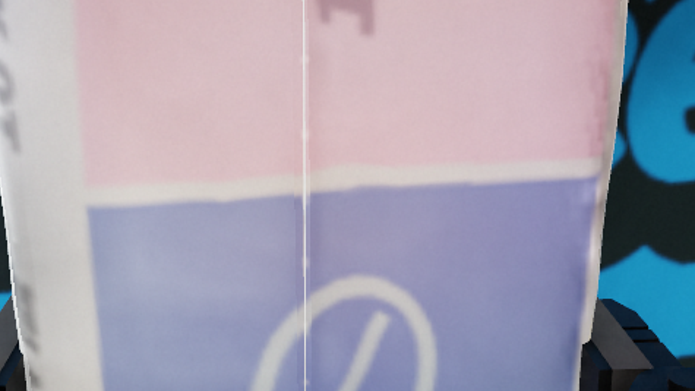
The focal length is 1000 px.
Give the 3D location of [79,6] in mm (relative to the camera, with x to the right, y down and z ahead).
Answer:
(-30, -21, 111)

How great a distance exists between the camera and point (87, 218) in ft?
0.387

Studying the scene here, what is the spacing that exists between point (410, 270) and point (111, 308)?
1.45 inches

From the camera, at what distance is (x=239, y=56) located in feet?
0.371

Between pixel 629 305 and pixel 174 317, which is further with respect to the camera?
pixel 629 305

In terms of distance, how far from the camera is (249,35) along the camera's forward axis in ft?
0.369

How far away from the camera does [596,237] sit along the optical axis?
122 mm

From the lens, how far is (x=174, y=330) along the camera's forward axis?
122 millimetres

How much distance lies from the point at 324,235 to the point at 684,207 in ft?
0.395

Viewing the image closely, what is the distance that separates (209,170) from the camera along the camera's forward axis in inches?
4.59

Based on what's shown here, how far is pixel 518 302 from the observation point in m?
0.123

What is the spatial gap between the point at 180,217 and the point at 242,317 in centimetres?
1.5

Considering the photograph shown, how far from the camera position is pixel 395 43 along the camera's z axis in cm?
11.3

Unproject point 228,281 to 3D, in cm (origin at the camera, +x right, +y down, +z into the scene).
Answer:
(-1.4, 1.0, 12.1)

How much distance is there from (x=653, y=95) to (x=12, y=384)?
0.142 meters

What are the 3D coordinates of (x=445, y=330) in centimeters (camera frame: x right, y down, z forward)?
(1.2, 1.7, 12.4)

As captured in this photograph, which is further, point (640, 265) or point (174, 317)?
point (640, 265)

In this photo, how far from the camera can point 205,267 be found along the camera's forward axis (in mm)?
120

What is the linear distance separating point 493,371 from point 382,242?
2.2 cm

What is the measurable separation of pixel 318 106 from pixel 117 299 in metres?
0.034

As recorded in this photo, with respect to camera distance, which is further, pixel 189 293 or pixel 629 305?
pixel 629 305
